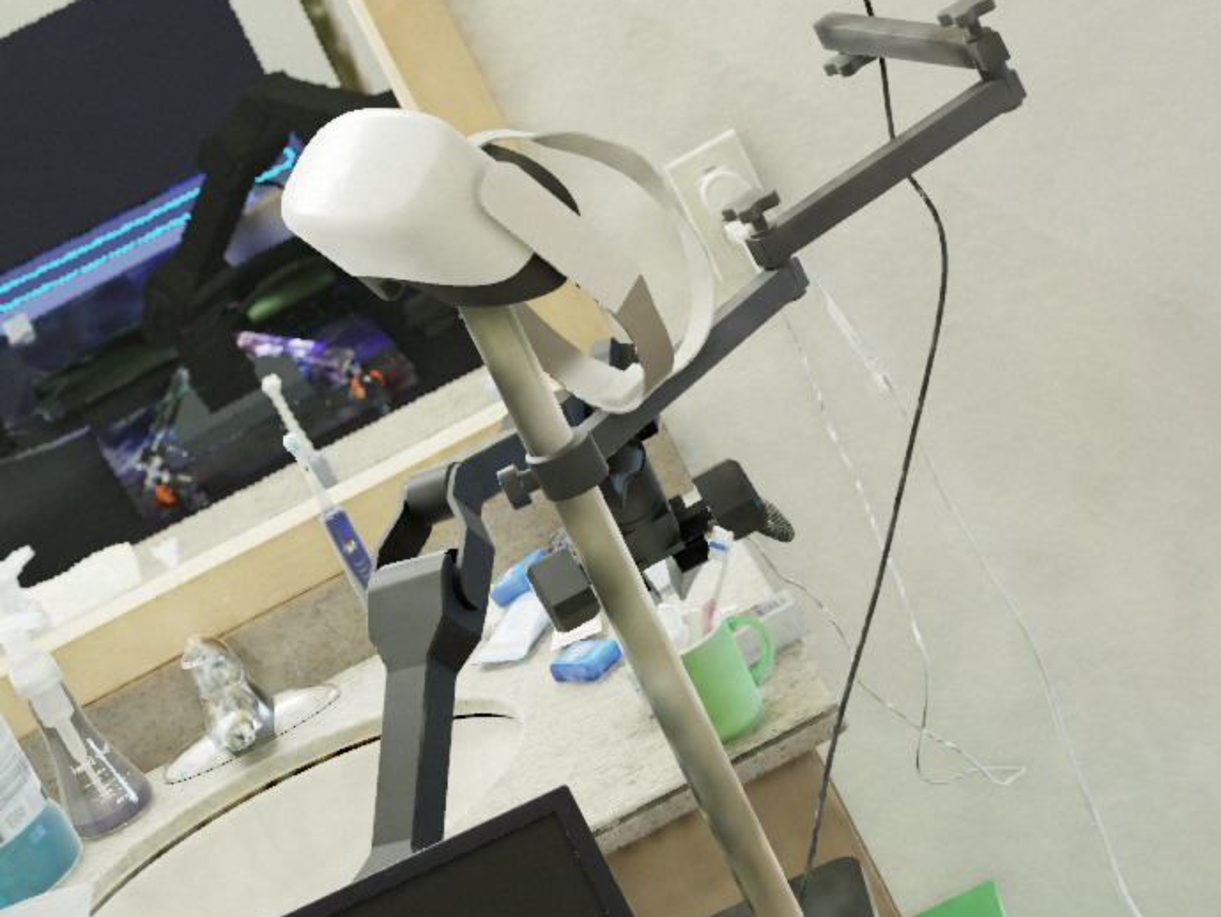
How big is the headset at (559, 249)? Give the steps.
True size ≈ 27.9 cm
Endpoints: (322, 128), (711, 327)
Size in the image = √((711 - 322)² + (327 - 128)²) = 437 px
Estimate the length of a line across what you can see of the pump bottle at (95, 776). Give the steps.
True size ≈ 12.7 cm
Endpoints: (47, 692), (123, 824)
Size in the image = √((123 - 47)² + (824 - 692)²) = 152 px
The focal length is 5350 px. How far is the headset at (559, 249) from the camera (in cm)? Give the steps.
Distance = focal length × true size / size in the image = 5350 × 27.9 / 437 = 341.6 cm
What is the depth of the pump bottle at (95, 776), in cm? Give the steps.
Distance = focal length × true size / size in the image = 5350 × 12.7 / 152 = 447.0 cm
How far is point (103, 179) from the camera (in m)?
4.358
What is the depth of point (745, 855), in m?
3.390
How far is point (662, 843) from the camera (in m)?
4.059
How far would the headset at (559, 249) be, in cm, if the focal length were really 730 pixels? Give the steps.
Distance = focal length × true size / size in the image = 730 × 27.9 / 437 = 46.6 cm
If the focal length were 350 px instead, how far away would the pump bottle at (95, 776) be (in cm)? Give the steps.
Distance = focal length × true size / size in the image = 350 × 12.7 / 152 = 29.2 cm
